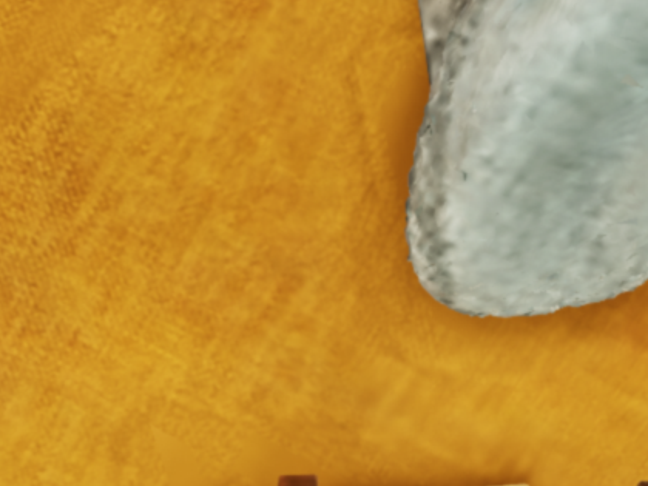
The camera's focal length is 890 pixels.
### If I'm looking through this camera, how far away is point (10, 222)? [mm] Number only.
226

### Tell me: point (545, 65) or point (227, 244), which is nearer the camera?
point (545, 65)

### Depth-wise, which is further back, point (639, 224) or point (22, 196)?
point (22, 196)

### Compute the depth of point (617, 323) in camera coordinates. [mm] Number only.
222

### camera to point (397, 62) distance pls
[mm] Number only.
216

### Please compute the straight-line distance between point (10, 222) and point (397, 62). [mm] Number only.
106

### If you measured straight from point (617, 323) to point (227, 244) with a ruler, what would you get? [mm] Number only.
99

